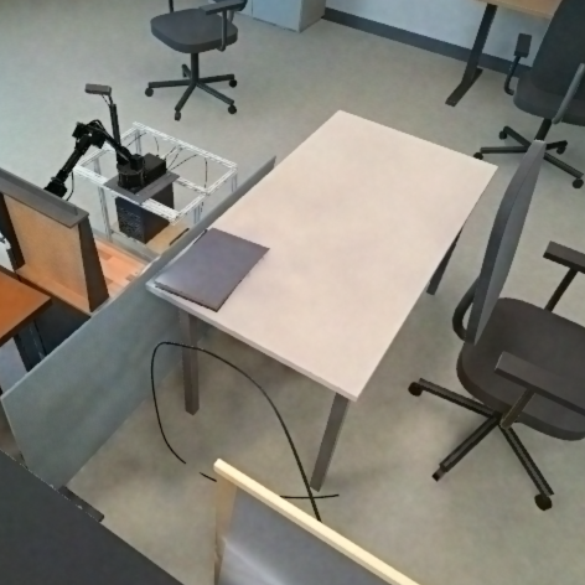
Prompt: Now determine: the laptop at pixel (231,257) or pixel (393,391), which is farther from the camera?
Response: pixel (393,391)

Prompt: Which sits in front relative to the camera, pixel (50,253) or pixel (206,465)?
Response: pixel (50,253)

Prompt: More than 410 cm between the camera and pixel (413,529)? Yes or no?
Response: no

Prompt: How far is the laptop at pixel (231,257) located from pixel (413,529)? [centimetres]
Response: 112

Prompt: Estimate the distance from the camera to pixel (27,361). [centimetres]
Response: 165

Prompt: Looking at this photo, what's the depth of pixel (511,501)? [centimetres]
Response: 208

